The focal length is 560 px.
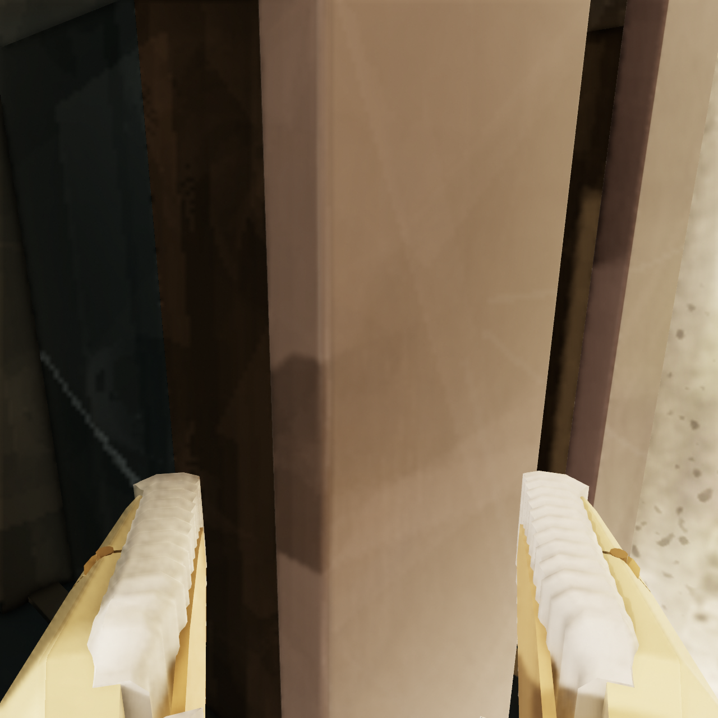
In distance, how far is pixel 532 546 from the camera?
10.8 centimetres

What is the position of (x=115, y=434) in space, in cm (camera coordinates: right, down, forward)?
(-20.4, 6.3, 46.9)

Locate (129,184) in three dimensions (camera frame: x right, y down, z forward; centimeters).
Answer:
(-15.3, -11.7, 37.4)

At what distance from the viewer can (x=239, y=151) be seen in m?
0.298

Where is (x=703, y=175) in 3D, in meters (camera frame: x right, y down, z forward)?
(0.310, -0.166, 0.505)

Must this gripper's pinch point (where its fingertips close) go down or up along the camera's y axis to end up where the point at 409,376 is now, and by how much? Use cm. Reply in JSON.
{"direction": "up", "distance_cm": 3.8}

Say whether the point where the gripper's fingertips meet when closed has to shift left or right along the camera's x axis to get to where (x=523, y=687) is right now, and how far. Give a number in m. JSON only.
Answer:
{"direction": "right", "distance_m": 0.030}

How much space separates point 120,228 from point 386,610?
0.332 m

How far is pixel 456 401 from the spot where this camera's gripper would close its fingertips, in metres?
0.043

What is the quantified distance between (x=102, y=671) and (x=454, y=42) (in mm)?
147

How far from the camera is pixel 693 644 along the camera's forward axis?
1.958 ft

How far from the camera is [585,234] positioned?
41.9 cm

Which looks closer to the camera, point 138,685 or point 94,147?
point 138,685

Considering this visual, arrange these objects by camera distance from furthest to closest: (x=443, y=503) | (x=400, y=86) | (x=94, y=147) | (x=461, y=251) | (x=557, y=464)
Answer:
1. (x=557, y=464)
2. (x=94, y=147)
3. (x=443, y=503)
4. (x=461, y=251)
5. (x=400, y=86)

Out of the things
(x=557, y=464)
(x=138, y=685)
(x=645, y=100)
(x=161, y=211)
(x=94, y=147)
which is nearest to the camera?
(x=138, y=685)

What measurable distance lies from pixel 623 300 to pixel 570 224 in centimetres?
14.1

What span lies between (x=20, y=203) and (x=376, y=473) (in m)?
0.491

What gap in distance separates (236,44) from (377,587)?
26.4 centimetres

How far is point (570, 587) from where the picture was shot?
0.084 m

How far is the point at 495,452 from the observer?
0.208 m

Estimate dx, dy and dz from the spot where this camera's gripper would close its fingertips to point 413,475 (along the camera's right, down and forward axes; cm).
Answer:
(1.5, -0.8, 0.0)

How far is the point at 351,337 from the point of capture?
0.130m

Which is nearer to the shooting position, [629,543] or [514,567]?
[514,567]

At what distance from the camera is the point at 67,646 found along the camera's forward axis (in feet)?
0.248

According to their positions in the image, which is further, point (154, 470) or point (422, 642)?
point (154, 470)

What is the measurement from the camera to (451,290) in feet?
0.528

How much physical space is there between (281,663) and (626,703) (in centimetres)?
11.6
